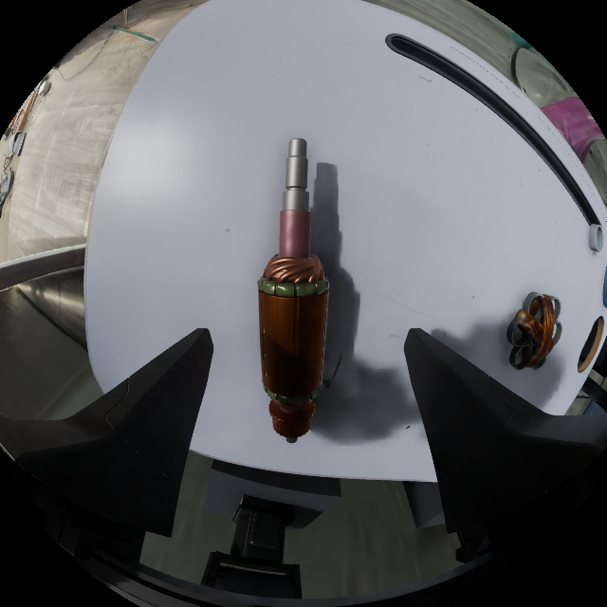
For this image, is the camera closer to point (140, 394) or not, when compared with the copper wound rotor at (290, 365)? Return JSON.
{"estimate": true}
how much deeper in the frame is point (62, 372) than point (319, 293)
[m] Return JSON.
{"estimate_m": 0.238}
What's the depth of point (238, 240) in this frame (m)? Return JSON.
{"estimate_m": 0.117}
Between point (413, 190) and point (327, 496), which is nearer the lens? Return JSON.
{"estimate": "point (413, 190)"}
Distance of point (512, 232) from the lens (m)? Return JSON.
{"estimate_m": 0.109}
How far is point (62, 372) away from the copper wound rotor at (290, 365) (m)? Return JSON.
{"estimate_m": 0.627}
